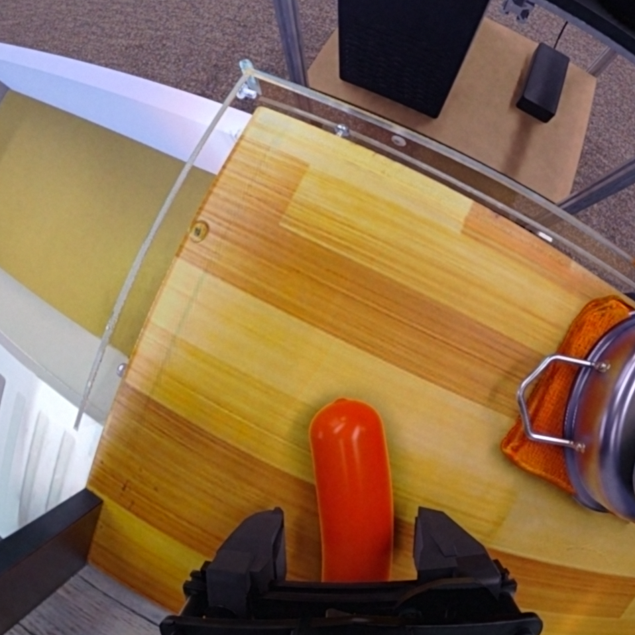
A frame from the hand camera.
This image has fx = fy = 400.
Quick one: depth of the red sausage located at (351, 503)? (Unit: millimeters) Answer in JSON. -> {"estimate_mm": 127}
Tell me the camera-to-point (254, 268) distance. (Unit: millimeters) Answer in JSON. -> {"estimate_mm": 160}
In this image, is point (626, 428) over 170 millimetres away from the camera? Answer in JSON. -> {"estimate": false}
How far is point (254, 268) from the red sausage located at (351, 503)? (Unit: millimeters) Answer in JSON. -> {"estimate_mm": 96}
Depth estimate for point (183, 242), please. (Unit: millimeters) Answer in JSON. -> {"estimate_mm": 162}
